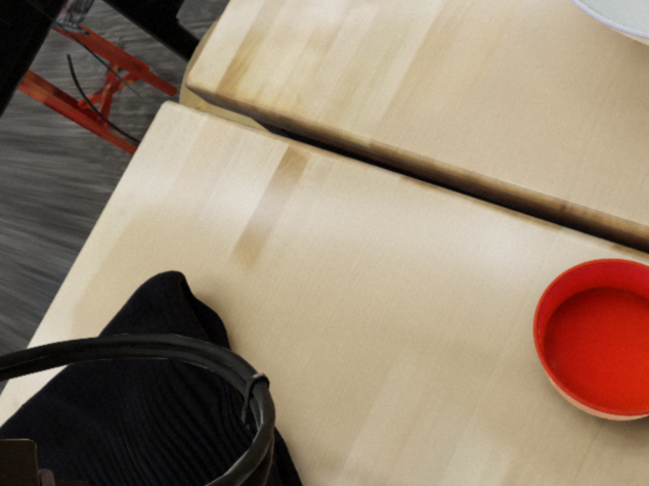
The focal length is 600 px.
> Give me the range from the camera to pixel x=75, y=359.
Around 247 mm
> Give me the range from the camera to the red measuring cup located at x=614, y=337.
Around 263 mm
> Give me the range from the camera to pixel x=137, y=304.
Around 399 mm
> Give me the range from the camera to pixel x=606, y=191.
Around 293 mm
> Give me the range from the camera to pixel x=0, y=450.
Around 271 mm
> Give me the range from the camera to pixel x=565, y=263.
Around 295 mm
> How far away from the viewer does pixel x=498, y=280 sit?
Around 312 mm
